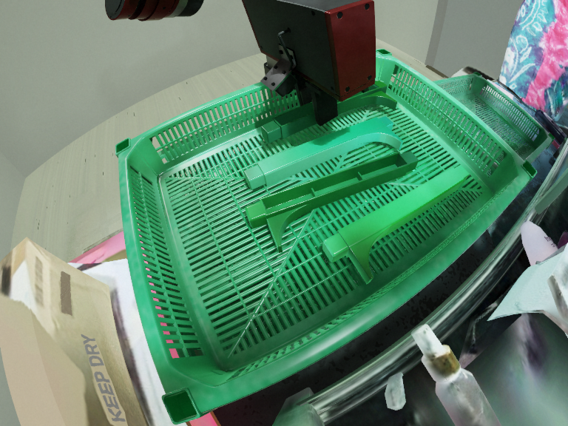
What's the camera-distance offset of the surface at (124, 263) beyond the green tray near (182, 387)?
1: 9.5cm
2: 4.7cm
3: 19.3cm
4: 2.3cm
1
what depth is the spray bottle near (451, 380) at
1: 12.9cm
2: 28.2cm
1
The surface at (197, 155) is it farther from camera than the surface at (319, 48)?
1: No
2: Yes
2
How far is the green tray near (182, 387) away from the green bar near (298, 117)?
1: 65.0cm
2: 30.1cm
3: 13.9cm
2
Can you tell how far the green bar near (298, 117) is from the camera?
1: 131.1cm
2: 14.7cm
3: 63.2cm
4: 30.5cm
4
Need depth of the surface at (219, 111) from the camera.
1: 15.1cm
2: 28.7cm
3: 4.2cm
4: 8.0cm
2
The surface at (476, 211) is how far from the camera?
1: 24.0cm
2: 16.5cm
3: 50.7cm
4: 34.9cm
1
